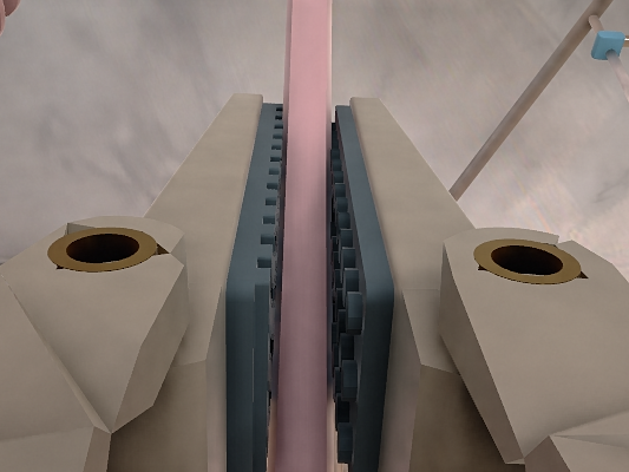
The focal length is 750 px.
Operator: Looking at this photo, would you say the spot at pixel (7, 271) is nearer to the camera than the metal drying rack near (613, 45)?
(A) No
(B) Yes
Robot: B
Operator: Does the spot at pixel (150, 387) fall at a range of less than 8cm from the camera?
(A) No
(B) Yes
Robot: B
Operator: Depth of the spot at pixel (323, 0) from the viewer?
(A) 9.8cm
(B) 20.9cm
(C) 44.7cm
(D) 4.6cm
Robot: A
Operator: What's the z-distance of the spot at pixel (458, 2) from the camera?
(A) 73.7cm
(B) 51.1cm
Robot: A
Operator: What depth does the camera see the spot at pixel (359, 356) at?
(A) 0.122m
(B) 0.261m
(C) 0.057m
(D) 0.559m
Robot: C
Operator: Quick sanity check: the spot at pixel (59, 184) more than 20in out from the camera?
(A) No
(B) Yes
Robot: B
